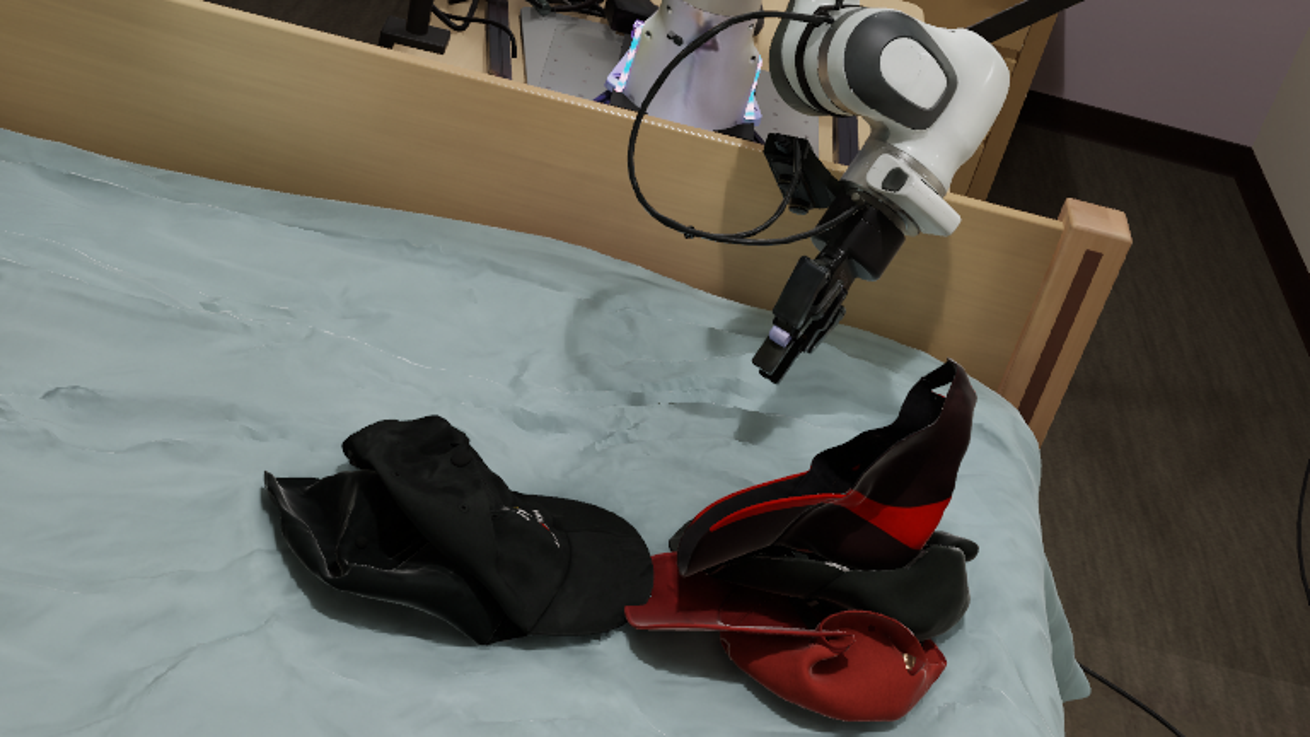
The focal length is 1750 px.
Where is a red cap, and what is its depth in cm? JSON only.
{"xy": [882, 681], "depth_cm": 135.1}
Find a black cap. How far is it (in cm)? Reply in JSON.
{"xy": [502, 534], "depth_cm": 137.7}
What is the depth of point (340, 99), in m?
1.783
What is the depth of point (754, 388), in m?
1.706
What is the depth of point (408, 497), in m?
1.340
